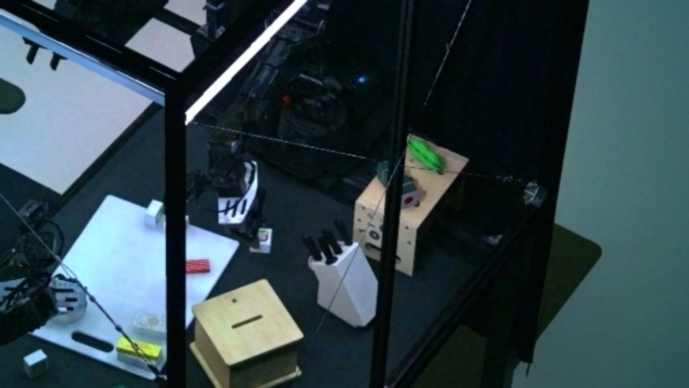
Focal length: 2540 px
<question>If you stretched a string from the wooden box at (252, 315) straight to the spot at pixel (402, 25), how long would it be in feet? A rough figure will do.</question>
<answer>3</answer>
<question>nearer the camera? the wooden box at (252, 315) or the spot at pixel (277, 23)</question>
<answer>spot at pixel (277, 23)</answer>
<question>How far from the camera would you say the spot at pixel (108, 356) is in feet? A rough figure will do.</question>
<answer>15</answer>
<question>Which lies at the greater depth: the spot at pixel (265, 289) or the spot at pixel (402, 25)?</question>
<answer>spot at pixel (265, 289)</answer>
